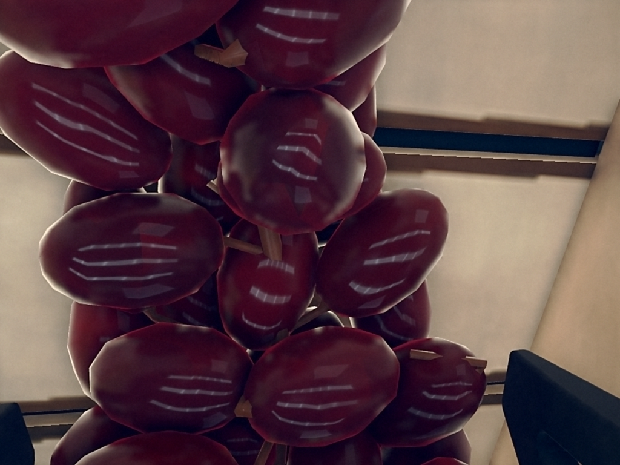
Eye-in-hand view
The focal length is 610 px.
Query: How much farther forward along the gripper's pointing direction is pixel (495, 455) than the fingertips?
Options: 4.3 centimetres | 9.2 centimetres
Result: 4.3 centimetres
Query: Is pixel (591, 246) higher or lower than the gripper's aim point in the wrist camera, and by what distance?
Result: Up: 0.7 centimetres.
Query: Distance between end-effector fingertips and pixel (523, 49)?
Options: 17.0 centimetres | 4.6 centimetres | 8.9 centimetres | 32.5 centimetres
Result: 8.9 centimetres
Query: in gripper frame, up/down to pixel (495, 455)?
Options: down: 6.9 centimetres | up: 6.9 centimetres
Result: down: 6.9 centimetres
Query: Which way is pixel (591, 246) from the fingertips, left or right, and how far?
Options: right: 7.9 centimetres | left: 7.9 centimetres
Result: right: 7.9 centimetres
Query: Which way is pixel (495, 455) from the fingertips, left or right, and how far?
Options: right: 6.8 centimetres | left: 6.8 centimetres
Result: right: 6.8 centimetres
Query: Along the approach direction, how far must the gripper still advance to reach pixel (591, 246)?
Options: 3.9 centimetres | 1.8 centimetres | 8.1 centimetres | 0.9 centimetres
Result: 3.9 centimetres
